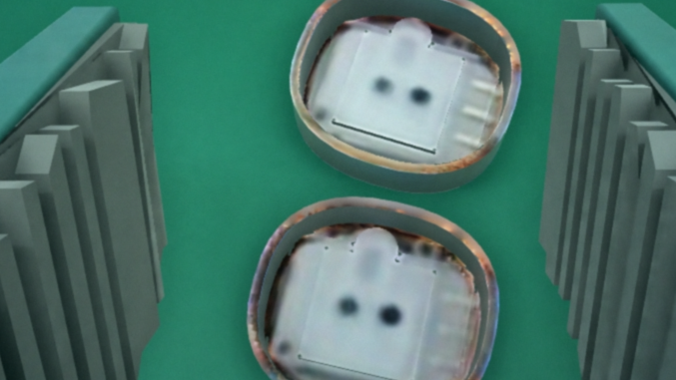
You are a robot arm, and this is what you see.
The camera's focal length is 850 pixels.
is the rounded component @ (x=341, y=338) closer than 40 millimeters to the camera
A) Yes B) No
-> B) No
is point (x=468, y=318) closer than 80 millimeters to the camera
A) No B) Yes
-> A) No
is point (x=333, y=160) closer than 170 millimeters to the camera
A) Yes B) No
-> A) Yes
